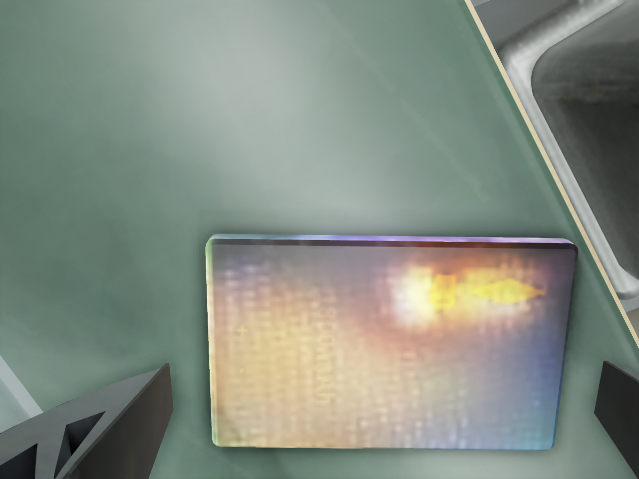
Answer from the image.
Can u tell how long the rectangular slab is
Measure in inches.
2.7
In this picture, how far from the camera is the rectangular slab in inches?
4.7
